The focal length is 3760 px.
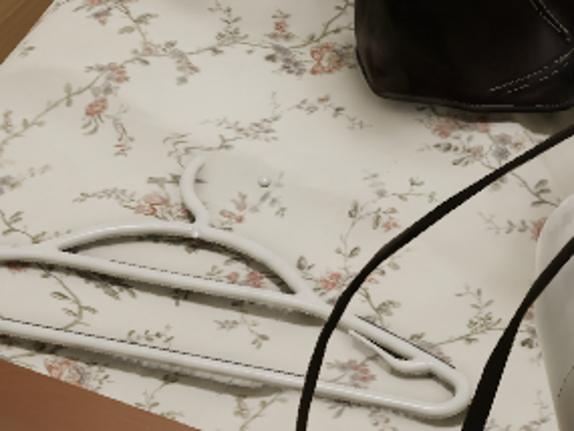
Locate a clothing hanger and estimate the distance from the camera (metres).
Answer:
(182,280), 2.428 metres

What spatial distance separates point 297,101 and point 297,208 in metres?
0.096

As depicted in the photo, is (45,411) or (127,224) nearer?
(45,411)

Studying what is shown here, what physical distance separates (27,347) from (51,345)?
15mm

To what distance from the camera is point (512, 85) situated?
2.555 metres

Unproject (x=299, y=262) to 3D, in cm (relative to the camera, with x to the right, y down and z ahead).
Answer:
(0.8, 3.1, 246.4)

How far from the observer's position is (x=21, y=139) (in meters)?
2.558

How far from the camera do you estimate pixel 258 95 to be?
2.571 m

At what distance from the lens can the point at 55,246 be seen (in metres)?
2.458

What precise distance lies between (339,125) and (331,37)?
102mm

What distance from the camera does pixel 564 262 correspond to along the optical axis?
1.732 meters

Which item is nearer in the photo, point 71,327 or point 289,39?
point 71,327

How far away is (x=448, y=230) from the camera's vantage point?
97.33 inches

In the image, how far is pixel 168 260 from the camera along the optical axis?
2.464 m

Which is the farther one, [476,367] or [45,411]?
[476,367]

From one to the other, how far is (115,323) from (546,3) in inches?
15.15

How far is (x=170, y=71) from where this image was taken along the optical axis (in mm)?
2581

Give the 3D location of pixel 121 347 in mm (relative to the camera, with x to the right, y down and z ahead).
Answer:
(-104, 83, 2376)
